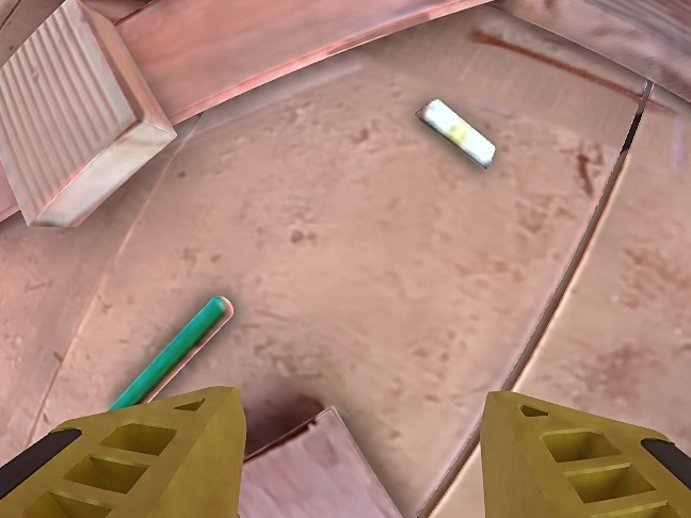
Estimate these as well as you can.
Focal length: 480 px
I want to know how far point (438, 90) is from the camera. Use a full sentence.
The distance from the camera to point (438, 90) is 21.9 cm.

Compute the depth of the green stick at pixel (156, 373) in camera coordinates. Use a full sentence.
In this image, the depth of the green stick at pixel (156, 373) is roughly 20.9 cm.

Find out if the long reddish plank at pixel (268, 7) is farther than 13 cm from the camera
Yep.

I want to know how far point (584, 195) is from the camera. Use a full sentence.
The camera sees point (584, 195) at a depth of 20.9 cm.

Please tell me the depth of the short grooved wood block at pixel (69, 100) as seen from the camera. Use a full sentence.
The scene depth at the short grooved wood block at pixel (69, 100) is 16.2 cm.

The small pale chip at pixel (466, 144) is how far from the camera? Use a full sentence.
Looking through the camera, the small pale chip at pixel (466, 144) is about 21.0 cm away.

As seen in the photo, which lies farther from the camera: point (420, 316) or point (82, 449)? Use a full sentence.
Comparing how far point (420, 316) and point (82, 449) are from the camera, the farther is point (420, 316).

Tell me which of point (143, 432) and point (476, 13) is more distant from the lens. Use a full sentence.
Between point (143, 432) and point (476, 13), the greater distance from the camera belongs to point (476, 13).

